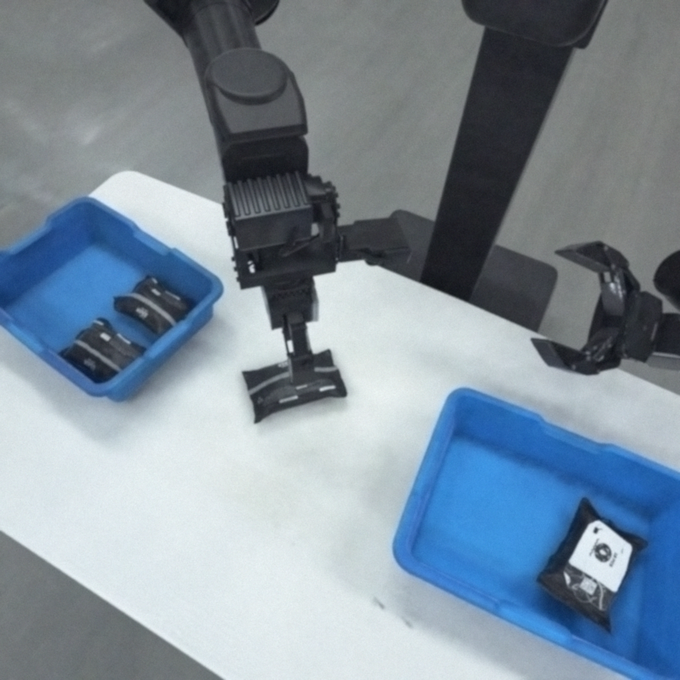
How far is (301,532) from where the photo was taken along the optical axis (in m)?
0.626

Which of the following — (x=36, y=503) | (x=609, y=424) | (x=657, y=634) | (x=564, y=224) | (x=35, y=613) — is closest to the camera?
(x=657, y=634)

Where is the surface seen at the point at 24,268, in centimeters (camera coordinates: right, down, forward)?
(-49.3, -11.1, 78.9)

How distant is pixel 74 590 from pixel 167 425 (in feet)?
2.820

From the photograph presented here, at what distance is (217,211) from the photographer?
3.041 ft

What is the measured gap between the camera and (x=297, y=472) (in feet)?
2.189

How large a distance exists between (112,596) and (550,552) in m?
0.523

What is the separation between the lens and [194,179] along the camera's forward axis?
2.095m

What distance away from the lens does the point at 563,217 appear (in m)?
2.043

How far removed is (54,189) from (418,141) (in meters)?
1.548

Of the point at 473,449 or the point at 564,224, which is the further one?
the point at 564,224

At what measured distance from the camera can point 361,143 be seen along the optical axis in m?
2.261

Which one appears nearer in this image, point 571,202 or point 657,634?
point 657,634

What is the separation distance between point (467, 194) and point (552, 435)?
644mm

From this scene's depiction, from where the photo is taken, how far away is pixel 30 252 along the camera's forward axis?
0.788 meters

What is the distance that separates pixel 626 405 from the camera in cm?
73.9

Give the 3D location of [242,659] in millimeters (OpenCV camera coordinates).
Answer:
(-106, 348, 552)
